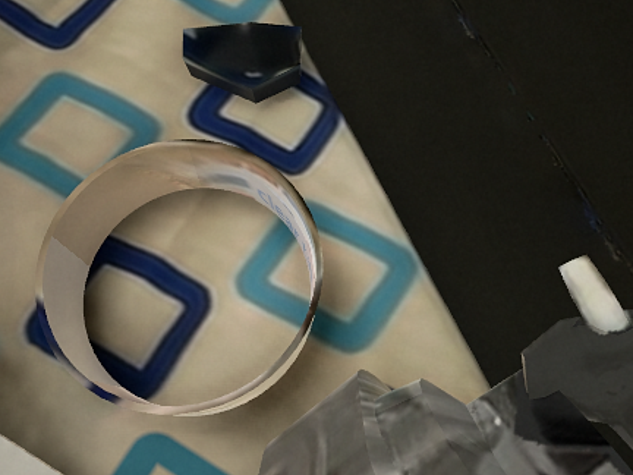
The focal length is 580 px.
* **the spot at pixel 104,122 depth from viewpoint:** 22.0 cm
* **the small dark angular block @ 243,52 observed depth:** 21.7 cm
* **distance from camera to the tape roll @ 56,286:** 17.5 cm
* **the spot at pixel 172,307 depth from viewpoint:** 20.1 cm
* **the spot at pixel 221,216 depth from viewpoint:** 21.1 cm
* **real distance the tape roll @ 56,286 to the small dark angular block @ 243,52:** 10.6 cm
